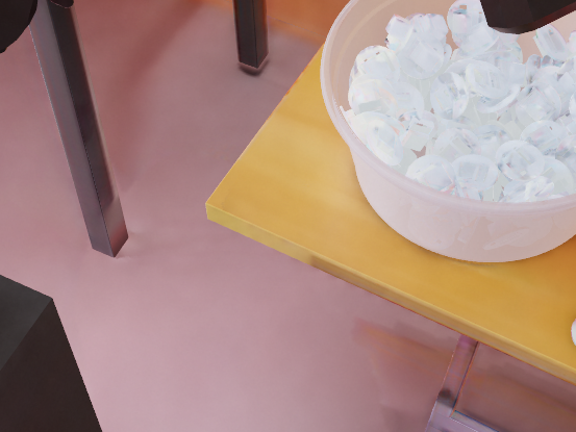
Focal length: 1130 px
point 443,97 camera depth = 81.0 cm.
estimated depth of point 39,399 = 82.2 cm.
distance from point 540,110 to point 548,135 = 1.9 cm.
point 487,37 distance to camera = 81.7 cm.
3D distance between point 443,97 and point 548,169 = 9.2 cm.
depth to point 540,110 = 78.7 cm.
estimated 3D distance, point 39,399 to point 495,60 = 40.8 cm.
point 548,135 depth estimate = 79.2 cm.
